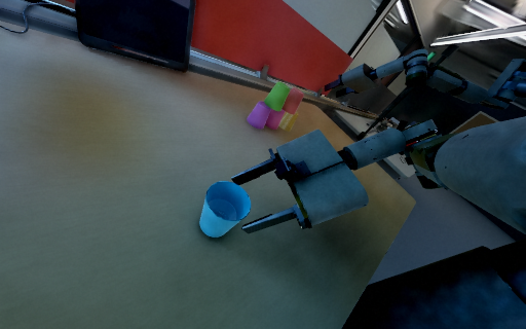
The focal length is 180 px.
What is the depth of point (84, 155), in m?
0.306
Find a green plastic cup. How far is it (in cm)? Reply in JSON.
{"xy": [276, 93], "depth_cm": 62.4}
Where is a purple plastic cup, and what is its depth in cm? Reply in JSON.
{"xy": [260, 116], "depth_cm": 64.8}
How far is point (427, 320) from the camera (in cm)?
36.6
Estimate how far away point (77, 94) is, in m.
0.388
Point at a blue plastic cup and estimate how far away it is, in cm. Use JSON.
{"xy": [227, 196], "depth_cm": 32.7}
